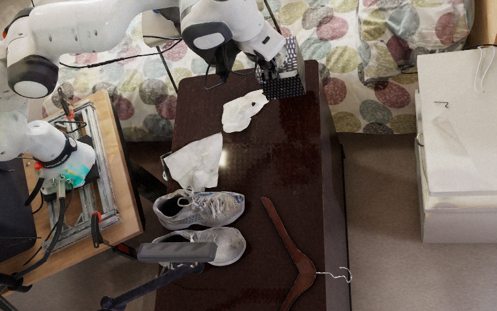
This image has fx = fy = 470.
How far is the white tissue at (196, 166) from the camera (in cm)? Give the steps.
Actual span ≈ 16.6 cm
Endpoints: (172, 177), (220, 157)
Span in pixels = √((220 − 172)² + (177 − 157)²) = 52 px
Depth = focal length × actual span ÷ span in pixels = 470 × 16.6 ÷ 52 = 150.0 cm
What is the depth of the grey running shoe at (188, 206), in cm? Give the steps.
Actual span ≈ 25.6 cm
Endpoints: (153, 209), (244, 203)
Span in pixels = √((244 − 153)² + (209 − 203)²) = 91 px
Depth = focal length × actual span ÷ span in pixels = 470 × 25.6 ÷ 91 = 132.2 cm
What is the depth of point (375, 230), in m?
2.00
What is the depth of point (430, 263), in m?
1.88
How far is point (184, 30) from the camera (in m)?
1.01
